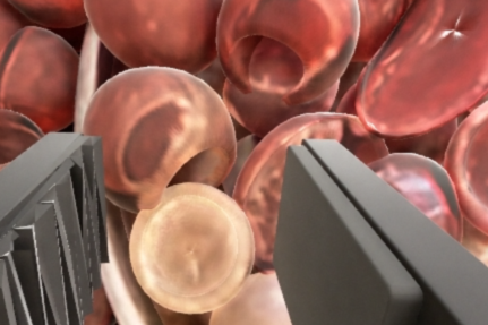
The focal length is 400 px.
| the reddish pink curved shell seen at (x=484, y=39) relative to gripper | right: 72 mm, up: 30 mm and forward: 32 mm |
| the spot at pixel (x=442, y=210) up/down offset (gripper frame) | down: 4 mm |
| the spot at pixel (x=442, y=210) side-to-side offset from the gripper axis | right: 56 mm |
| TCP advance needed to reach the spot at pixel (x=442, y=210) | 6 mm |
